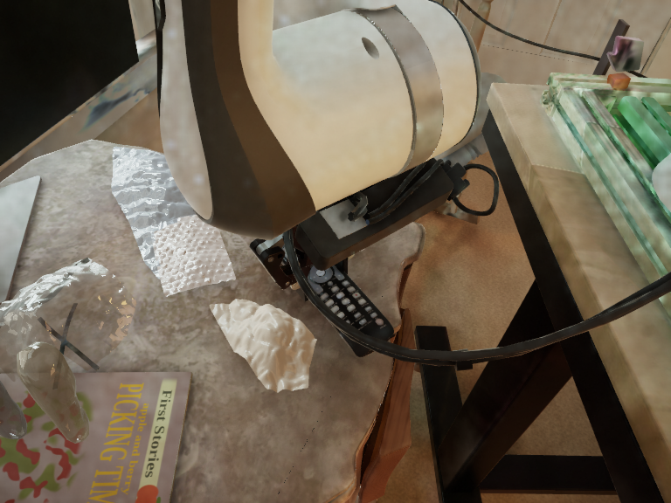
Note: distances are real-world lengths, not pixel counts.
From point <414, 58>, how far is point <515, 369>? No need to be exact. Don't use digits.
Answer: Forty-five centimetres
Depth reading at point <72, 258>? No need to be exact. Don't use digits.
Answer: Sixty centimetres
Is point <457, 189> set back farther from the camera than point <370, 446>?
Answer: No
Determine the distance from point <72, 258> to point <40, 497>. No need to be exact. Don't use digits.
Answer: Twenty-nine centimetres
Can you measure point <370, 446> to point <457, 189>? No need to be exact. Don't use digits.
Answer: Twenty-nine centimetres
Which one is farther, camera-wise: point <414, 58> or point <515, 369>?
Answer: Point <515, 369>
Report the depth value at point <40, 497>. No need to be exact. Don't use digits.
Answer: Forty-one centimetres
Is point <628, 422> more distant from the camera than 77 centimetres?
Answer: No
